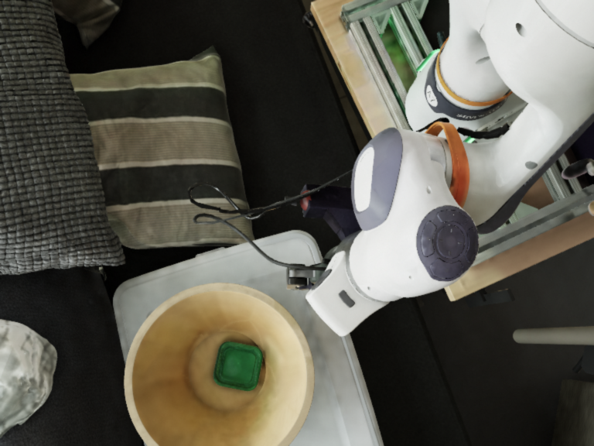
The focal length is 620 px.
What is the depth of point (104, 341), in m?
1.18
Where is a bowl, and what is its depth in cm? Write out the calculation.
Position in the image: (168, 405)
Edges: (126, 364), (313, 364)
Apparent span = 313 − 126 = 187 px
Physical span ≈ 30.8 cm
Depth = focal length × physical span / apparent span = 620 × 30.8 / 187 = 102.1 cm
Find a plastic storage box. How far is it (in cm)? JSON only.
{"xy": [370, 426], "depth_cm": 113.2}
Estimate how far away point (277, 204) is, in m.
0.74
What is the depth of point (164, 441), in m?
1.02
